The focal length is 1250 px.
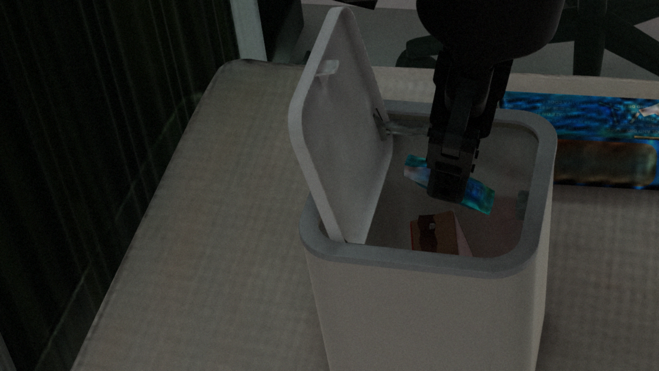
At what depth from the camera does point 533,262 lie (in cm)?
70.6

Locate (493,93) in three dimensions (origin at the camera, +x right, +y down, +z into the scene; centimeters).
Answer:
(8.7, -4.9, 66.7)

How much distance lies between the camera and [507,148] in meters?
0.810

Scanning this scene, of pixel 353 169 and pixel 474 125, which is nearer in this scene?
pixel 474 125

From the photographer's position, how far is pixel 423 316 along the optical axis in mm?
734

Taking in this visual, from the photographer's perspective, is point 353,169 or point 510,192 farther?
point 510,192

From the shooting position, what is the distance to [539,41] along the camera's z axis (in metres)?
0.632

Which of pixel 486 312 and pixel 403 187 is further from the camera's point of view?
pixel 403 187

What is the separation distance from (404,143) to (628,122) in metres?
0.208

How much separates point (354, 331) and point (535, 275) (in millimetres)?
116

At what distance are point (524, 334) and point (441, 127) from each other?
16.9cm

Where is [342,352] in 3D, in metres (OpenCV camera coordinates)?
(0.008, 0.104, 0.780)

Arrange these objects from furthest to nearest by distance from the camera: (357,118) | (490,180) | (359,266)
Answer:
(490,180) > (357,118) > (359,266)

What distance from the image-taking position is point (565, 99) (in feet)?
3.170

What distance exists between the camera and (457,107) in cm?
64.3

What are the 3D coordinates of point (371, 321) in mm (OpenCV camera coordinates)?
(25, 81, 749)

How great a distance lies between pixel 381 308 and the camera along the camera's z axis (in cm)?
73.8

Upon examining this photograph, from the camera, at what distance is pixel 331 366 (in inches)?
31.75

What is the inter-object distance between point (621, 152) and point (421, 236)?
22.4 centimetres

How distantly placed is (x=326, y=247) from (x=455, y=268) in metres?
0.076

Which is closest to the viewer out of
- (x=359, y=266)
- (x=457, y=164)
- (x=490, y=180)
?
(x=457, y=164)

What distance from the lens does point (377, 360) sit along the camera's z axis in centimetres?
77.6

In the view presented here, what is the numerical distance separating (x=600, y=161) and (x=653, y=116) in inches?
2.03
